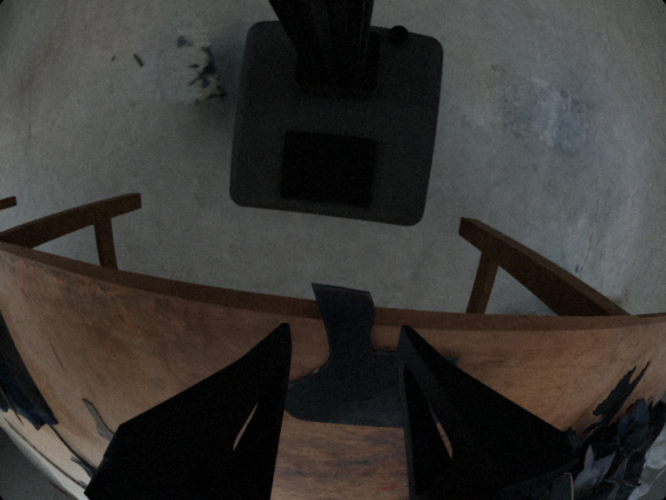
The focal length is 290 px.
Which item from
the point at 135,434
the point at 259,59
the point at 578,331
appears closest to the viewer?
the point at 135,434

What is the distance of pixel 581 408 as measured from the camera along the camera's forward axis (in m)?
0.152

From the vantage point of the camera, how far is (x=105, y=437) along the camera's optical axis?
0.670ft

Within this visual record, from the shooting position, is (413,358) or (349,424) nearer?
(413,358)

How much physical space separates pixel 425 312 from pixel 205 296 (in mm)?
117

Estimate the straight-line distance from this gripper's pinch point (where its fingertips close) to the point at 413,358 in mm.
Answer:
33

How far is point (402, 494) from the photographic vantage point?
7.44 inches

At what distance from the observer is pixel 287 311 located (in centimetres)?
13.5

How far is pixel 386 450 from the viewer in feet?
0.536

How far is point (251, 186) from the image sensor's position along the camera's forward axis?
24.48 inches

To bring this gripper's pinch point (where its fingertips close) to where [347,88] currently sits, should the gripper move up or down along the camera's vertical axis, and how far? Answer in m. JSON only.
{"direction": "up", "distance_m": 0.342}

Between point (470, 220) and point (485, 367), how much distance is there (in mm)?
716

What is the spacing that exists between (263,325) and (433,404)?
0.306 ft

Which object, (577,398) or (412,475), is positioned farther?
(577,398)

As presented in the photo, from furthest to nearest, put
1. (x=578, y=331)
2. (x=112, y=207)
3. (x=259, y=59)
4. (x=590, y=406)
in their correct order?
(x=112, y=207), (x=259, y=59), (x=590, y=406), (x=578, y=331)

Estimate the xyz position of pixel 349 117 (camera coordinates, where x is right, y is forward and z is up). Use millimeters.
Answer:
(34, 565, 283)

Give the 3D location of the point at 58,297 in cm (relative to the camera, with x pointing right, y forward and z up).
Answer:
(-21.0, 14.4, -3.6)

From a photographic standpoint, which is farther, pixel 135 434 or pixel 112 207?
pixel 112 207

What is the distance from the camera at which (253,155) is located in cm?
60.0

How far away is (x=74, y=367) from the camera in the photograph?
6.66 inches

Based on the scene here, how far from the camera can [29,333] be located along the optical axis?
0.167 metres

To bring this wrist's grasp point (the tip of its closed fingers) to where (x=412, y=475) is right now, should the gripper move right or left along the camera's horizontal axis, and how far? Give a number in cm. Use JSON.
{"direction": "right", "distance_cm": 2.1}

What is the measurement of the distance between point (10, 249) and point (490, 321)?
0.395 m

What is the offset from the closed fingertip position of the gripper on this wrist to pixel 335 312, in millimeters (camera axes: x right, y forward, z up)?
(-4, 18, 6)

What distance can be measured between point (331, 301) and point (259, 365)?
5.9cm

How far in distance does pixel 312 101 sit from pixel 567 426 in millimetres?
673

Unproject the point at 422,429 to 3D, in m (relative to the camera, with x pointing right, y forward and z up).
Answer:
(0.030, 0.080, -0.060)
